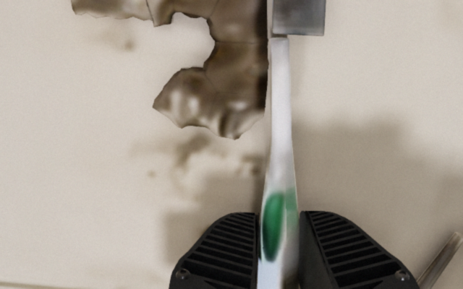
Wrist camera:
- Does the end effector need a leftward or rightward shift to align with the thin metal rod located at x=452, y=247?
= right
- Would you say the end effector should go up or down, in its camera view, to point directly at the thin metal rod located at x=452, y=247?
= down
